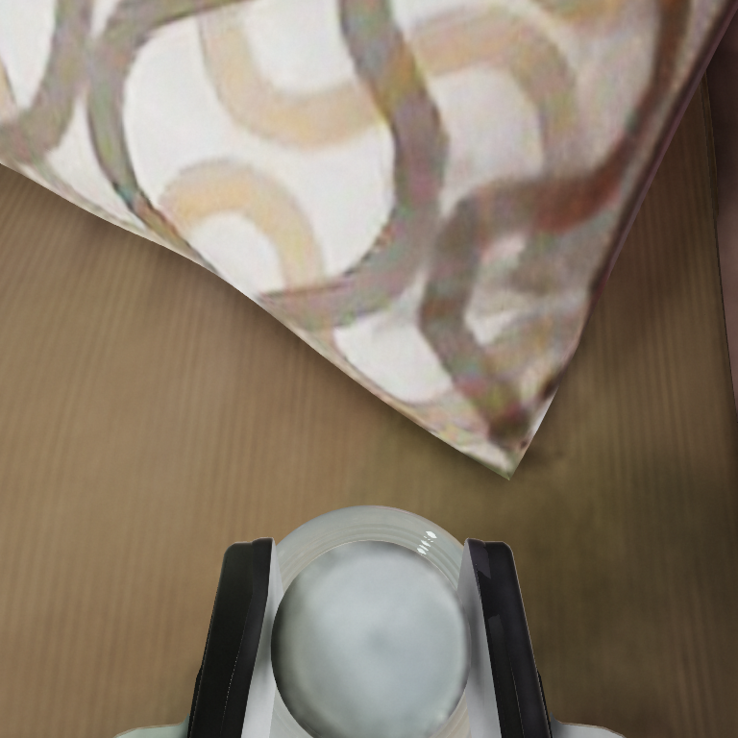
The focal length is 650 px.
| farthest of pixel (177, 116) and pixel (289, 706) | pixel (177, 116) |
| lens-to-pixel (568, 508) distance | 31.7 centimetres |
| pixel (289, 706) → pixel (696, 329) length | 33.4 centimetres |
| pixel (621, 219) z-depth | 27.8 centimetres |
